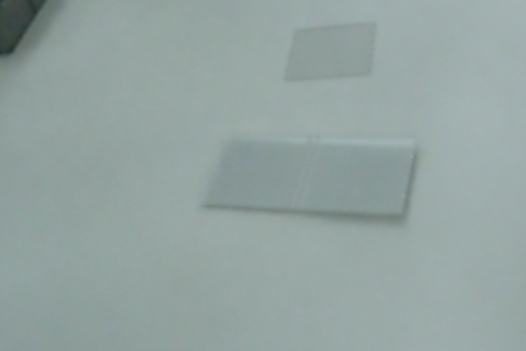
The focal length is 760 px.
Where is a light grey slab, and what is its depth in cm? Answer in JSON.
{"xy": [364, 176], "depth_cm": 37.9}
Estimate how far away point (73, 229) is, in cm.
42.1
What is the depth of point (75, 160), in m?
0.461
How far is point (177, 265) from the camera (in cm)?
38.3
